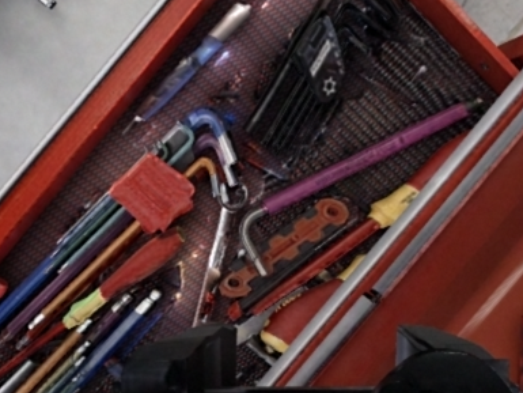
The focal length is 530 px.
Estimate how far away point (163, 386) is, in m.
0.115
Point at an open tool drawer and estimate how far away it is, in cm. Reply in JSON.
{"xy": [40, 185], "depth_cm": 31.9}
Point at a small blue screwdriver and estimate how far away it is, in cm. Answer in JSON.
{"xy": [232, 16], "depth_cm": 34.5}
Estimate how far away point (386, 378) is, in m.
0.109
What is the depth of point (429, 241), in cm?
26.6
